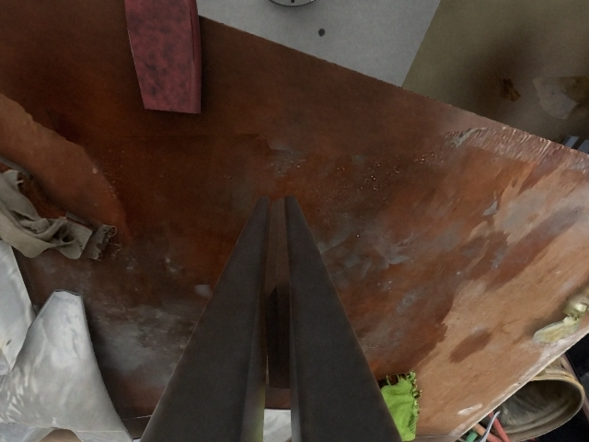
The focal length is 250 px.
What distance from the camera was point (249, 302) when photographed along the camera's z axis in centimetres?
3.3

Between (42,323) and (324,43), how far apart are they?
0.610 m

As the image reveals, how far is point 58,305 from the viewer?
253mm

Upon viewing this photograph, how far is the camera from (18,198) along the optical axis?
19.1 cm

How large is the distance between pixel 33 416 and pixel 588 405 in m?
1.266

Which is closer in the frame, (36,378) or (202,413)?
(202,413)

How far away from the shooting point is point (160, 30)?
0.511 ft

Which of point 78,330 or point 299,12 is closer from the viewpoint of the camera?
point 78,330

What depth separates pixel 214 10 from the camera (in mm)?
446

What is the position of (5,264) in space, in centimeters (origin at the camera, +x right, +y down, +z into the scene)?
(-27.9, 4.3, 22.1)

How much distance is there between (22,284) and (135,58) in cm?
26.9

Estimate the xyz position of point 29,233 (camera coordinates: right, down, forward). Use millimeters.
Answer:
(-234, 12, 204)

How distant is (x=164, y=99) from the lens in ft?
0.572

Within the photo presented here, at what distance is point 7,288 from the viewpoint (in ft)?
0.737

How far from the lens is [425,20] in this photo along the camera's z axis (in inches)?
19.08

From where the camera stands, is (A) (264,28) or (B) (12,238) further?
(A) (264,28)

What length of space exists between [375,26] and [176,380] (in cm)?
62.1

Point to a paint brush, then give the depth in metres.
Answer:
(580, 298), 0.303 metres
